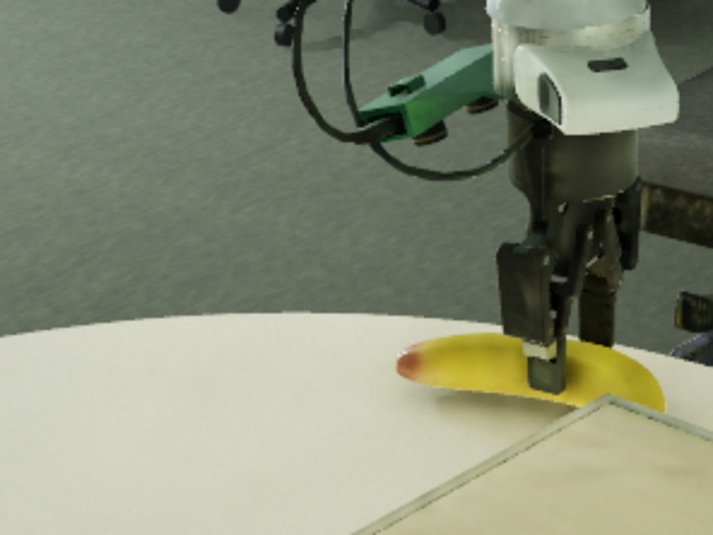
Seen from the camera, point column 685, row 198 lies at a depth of 131.4 centimeters.
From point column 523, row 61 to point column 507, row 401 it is 22.7 centimeters.
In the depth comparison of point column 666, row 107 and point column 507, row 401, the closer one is point column 666, row 107.
